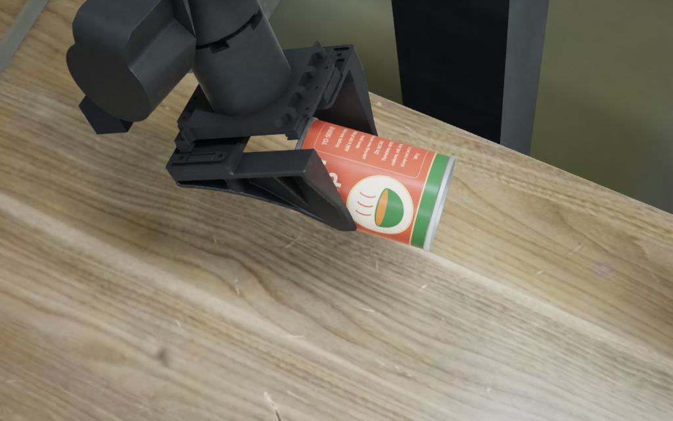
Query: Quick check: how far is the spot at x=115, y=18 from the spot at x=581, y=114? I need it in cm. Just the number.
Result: 137.5
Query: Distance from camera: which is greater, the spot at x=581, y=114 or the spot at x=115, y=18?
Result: spot at x=581, y=114
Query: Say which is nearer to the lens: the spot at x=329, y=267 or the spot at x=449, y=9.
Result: spot at x=329, y=267
